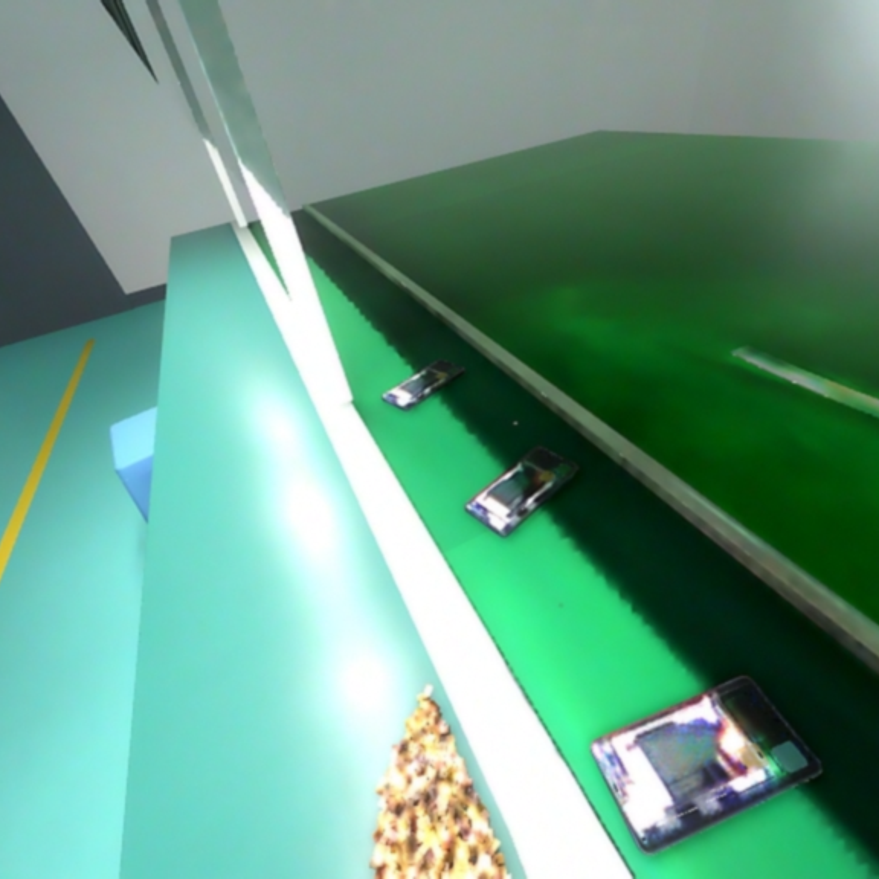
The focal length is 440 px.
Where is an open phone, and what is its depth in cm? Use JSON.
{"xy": [533, 482], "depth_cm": 63.5}
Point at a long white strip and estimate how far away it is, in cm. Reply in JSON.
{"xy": [478, 676], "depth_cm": 43.0}
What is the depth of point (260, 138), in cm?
56.3
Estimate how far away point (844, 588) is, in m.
0.46
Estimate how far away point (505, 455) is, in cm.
69.8
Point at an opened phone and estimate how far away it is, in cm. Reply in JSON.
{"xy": [647, 774], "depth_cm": 36.9}
